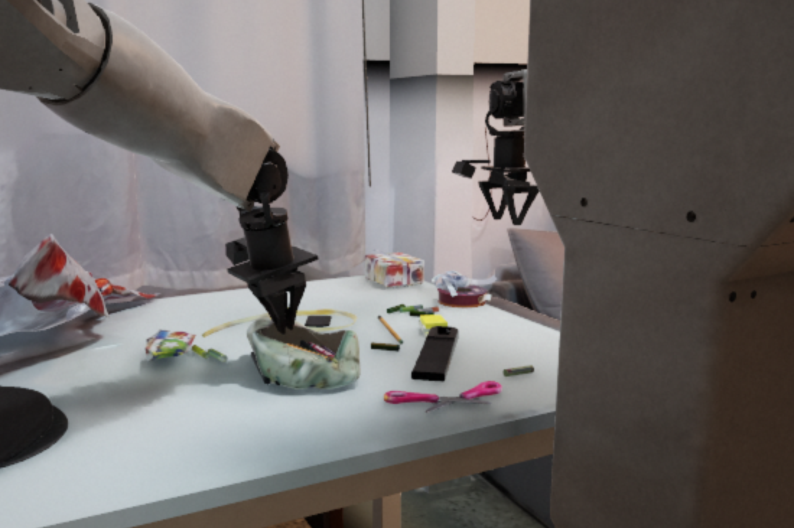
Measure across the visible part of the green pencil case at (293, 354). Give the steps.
Real size ≈ 13.6 cm
Edges: (254, 352), (359, 358)
Apparent size = sqrt((359 - 254)^2 + (358 - 352)^2) = 105 px
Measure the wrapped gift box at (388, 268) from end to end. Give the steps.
Real size ≈ 12.9 cm
Edges: (365, 265), (424, 274)
Apparent size = sqrt((424 - 365)^2 + (274 - 265)^2) = 60 px
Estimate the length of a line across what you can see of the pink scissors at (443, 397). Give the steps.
Real size ≈ 14.4 cm
Edges: (388, 403), (500, 392)
Apparent size = sqrt((500 - 388)^2 + (403 - 392)^2) = 113 px
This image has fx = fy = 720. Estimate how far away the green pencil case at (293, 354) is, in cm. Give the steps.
Distance from the camera = focal length * real size / apparent size = 720 * 13.6 / 105 = 93.3 cm
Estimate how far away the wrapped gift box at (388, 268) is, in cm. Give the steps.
Distance from the camera = focal length * real size / apparent size = 720 * 12.9 / 60 = 154.8 cm
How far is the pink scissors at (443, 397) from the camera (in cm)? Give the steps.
Distance from the camera = focal length * real size / apparent size = 720 * 14.4 / 113 = 91.8 cm
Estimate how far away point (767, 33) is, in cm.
44.6
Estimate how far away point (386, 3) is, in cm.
199.7
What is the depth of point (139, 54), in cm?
62.1
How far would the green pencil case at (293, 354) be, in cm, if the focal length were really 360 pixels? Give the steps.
Distance from the camera = focal length * real size / apparent size = 360 * 13.6 / 105 = 46.6 cm
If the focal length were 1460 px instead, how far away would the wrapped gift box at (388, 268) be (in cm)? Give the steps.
Distance from the camera = focal length * real size / apparent size = 1460 * 12.9 / 60 = 313.9 cm
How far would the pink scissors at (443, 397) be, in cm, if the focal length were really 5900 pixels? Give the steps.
Distance from the camera = focal length * real size / apparent size = 5900 * 14.4 / 113 = 751.9 cm
